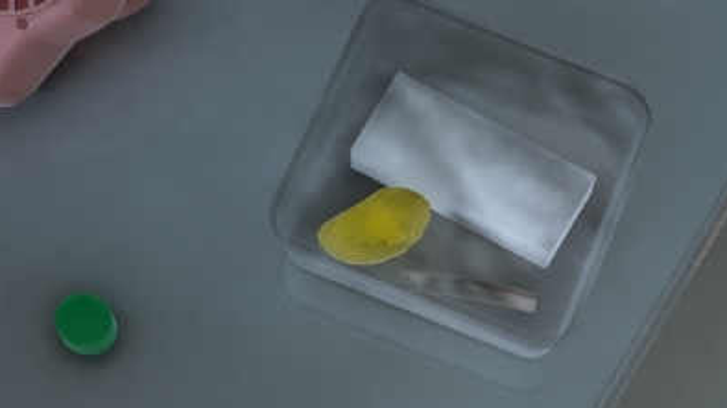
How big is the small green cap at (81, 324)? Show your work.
Actual size ≈ 2.4 cm
Opposite edges: (55, 324), (116, 324)
Size in the image = 116 - 55 = 61 px
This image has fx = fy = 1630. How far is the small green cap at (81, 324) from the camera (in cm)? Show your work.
Depth = focal length × actual size / size in the image = 1630 × 2.4 / 61 = 64.1 cm
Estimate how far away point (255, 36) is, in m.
0.68
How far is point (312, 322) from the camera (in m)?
0.64
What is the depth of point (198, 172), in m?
0.65
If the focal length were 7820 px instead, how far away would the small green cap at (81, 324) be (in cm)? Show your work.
Depth = focal length × actual size / size in the image = 7820 × 2.4 / 61 = 307.7 cm
